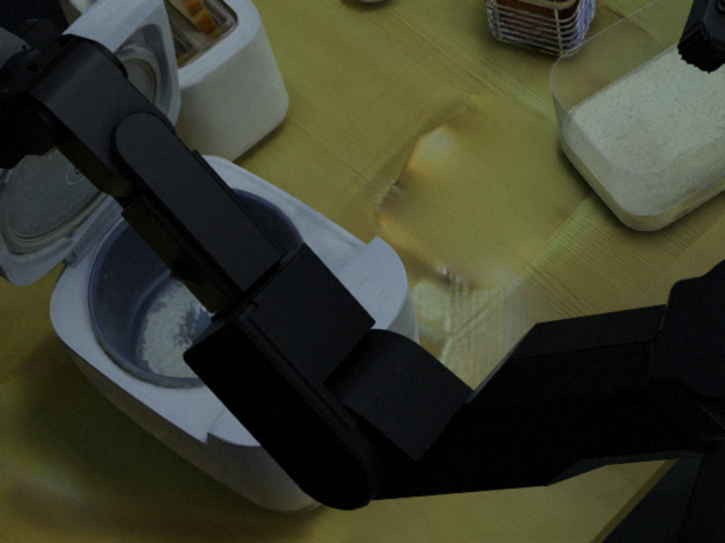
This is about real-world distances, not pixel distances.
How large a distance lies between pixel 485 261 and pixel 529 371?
0.651m

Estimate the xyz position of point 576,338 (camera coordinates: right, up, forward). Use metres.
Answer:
(0.140, -0.044, 1.465)

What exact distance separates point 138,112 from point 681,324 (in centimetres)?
42.2

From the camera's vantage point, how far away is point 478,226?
2.140 m

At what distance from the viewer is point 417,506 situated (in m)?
2.007

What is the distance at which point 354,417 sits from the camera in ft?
5.162

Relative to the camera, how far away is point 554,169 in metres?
2.159

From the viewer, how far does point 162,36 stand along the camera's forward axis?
74.14 inches

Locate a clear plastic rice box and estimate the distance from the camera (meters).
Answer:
(653,31), 2.136 meters

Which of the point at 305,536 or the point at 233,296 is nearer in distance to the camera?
the point at 233,296

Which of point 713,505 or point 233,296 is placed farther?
point 713,505

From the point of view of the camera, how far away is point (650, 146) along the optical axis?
6.943 ft

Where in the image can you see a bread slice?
[189,7]

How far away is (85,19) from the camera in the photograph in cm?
182.5

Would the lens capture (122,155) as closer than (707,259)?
Yes

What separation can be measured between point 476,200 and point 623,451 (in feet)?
2.398

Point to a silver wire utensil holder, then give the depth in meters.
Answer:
(504, 32), 2.235 meters

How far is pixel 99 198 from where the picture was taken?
1992mm

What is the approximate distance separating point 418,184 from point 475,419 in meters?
0.691

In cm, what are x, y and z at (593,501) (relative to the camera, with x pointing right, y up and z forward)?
(20.4, -20.4, 198.3)
